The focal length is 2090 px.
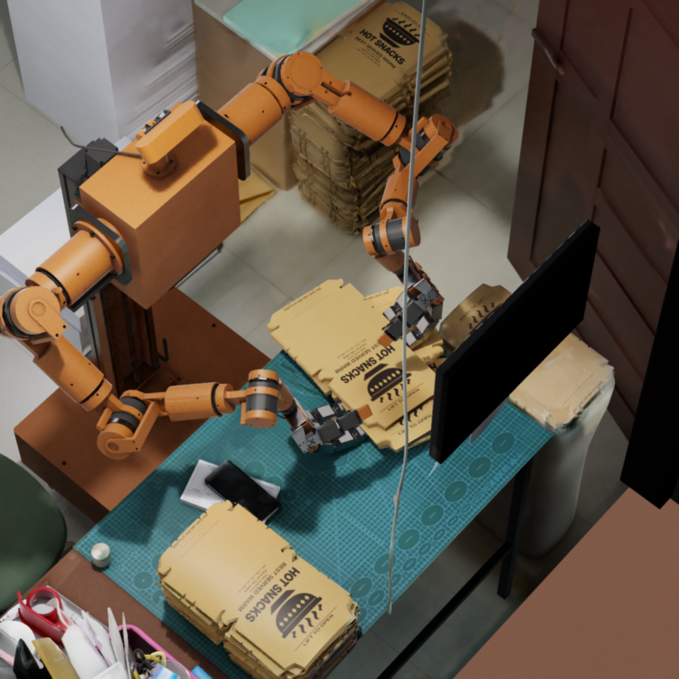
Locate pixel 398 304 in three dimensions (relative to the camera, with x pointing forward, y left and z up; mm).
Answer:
(4748, -133, 80)

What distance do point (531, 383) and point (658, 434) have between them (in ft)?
1.740

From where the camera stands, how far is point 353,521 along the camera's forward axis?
4529 millimetres

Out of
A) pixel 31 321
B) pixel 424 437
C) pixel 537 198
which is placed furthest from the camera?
pixel 537 198

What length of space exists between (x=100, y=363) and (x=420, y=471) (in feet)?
3.265

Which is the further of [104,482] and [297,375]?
[104,482]

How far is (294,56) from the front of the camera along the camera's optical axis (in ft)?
14.552

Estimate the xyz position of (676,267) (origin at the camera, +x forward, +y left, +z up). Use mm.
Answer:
(4627, -746, 160)

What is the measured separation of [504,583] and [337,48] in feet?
4.821

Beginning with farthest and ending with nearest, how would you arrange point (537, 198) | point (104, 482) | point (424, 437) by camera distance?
point (537, 198)
point (104, 482)
point (424, 437)

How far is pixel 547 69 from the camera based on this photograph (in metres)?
5.066

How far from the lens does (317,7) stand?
18.047 ft

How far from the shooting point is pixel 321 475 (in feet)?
15.055

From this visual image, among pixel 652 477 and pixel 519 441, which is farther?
pixel 652 477

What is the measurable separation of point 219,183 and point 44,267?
0.420 meters

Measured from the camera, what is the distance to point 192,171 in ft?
13.964

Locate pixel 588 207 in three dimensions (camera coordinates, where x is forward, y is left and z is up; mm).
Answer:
(5164, -614, 326)

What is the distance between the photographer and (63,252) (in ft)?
13.790

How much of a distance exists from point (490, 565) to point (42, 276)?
142.9cm

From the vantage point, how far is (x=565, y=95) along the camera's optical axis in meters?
5.040

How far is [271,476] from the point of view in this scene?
15.048 feet

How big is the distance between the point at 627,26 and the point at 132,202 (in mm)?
1178

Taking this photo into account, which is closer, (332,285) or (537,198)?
(332,285)
